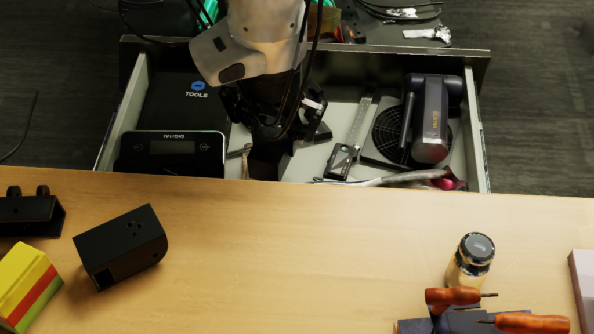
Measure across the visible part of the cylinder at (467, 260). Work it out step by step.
True size ~ 3.6 cm
Endpoints: (452, 254), (489, 270)
Apparent size = sqrt((489 - 452)**2 + (270 - 254)**2) = 40 px
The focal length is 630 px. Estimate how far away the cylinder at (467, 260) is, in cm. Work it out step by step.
Distance = focal length * true size / apparent size = 630 * 3.6 / 40 = 56.7 cm
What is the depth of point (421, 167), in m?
0.91
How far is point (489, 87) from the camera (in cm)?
212.0
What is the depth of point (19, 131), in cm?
204.4
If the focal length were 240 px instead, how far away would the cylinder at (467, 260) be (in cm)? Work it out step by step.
Distance = focal length * true size / apparent size = 240 * 3.6 / 40 = 21.6 cm
